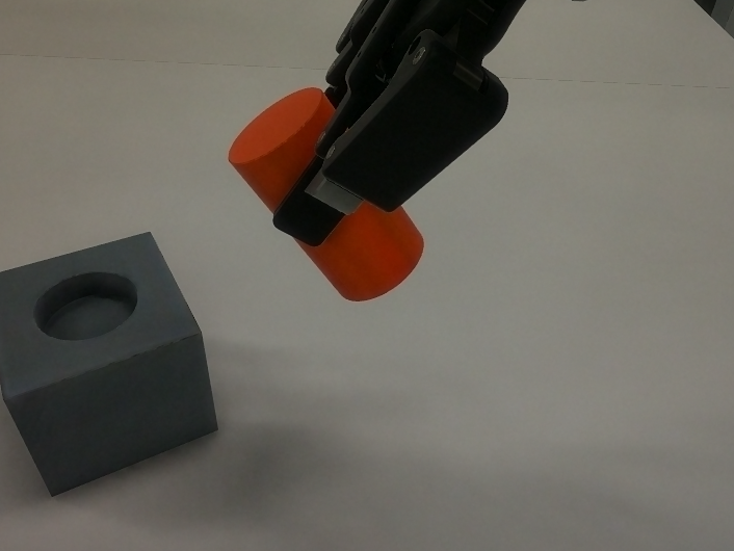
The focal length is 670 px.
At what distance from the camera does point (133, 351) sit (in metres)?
0.312

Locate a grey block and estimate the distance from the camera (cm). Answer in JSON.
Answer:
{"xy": [107, 339], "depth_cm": 31.7}

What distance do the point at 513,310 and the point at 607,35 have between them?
0.542m

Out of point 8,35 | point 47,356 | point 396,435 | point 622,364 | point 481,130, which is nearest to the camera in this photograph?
point 481,130

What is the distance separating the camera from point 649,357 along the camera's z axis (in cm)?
43.1

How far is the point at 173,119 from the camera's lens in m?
0.636

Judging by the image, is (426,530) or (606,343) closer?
(426,530)

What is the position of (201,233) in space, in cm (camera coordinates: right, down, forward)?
(-12.6, -3.2, 50.7)

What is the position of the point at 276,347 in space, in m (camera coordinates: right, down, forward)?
(-0.057, 0.046, 0.423)

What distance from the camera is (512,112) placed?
2.211ft

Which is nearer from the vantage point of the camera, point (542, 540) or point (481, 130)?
point (481, 130)

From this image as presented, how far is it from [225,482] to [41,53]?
1.946 ft

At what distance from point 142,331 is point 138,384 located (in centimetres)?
2.6

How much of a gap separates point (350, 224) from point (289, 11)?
684 mm

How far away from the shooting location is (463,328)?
0.444m

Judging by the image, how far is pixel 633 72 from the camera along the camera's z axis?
760mm

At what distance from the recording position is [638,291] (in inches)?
18.84

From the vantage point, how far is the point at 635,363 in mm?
427
